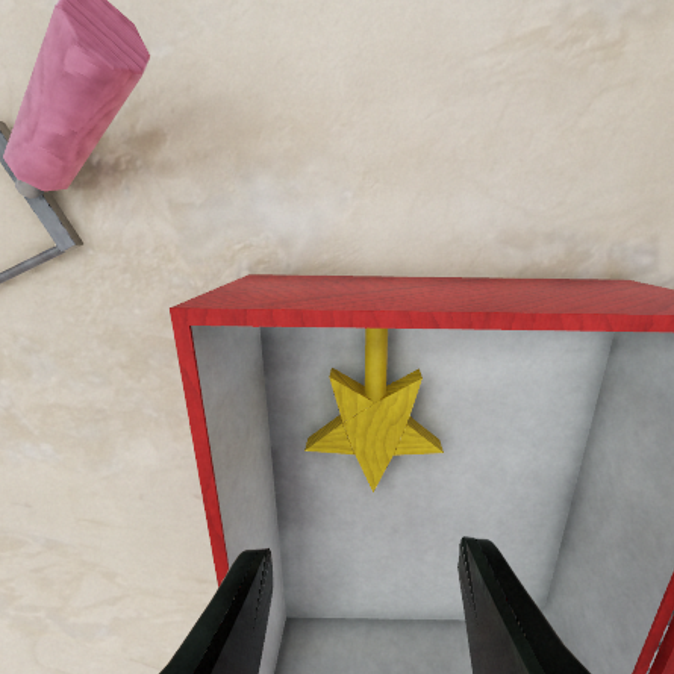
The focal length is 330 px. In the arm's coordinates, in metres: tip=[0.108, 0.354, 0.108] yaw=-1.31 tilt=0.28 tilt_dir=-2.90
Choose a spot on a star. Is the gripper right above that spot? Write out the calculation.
Star: pixel (385, 421)
Where the gripper would land: (371, 421)
Offset right in the picture ~ 0.007 m
Offset up in the picture ~ 0.000 m
Picture right, in the arm's axes = (cos(yaw), sin(yaw)) = (cos(-1.31), sin(-1.31)) = (0.258, -0.966)
Picture up, in the arm's axes = (-sin(yaw), cos(yaw)) = (0.966, 0.258)
Move = offset right * picture right + offset up * picture up = 0.007 * (0.258, -0.966) + 0.000 * (0.966, 0.258) = (0.002, -0.007) m
Goal = tip + move = (0.108, 0.354) + (0.002, -0.007) = (0.110, 0.347) m
Distance to move = sqrt(0.002**2 + (-0.007)**2) = 0.007 m
Lined up (within 0.02 m)? 0.007 < 0.02, so yes
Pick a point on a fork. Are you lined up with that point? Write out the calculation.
Fork: pixel (111, 52)
Where the gripper would land: (371, 421)
Offset right in the picture ~ -0.064 m
Offset up in the picture ~ 0.129 m
Picture right, in the arm's axes = (cos(yaw), sin(yaw)) = (cos(-1.31), sin(-1.31)) = (0.258, -0.966)
Picture up, in the arm's axes = (-sin(yaw), cos(yaw)) = (0.966, 0.258)
Move = offset right * picture right + offset up * picture up = -0.064 * (0.258, -0.966) + 0.129 * (0.966, 0.258) = (0.108, 0.095) m
Goal = tip + move = (0.108, 0.354) + (0.108, 0.095) = (0.216, 0.449) m
Distance to move = sqrt(0.108**2 + 0.095**2) = 0.144 m
Lined up (within 0.02 m)? 0.144 >= 0.02, so no
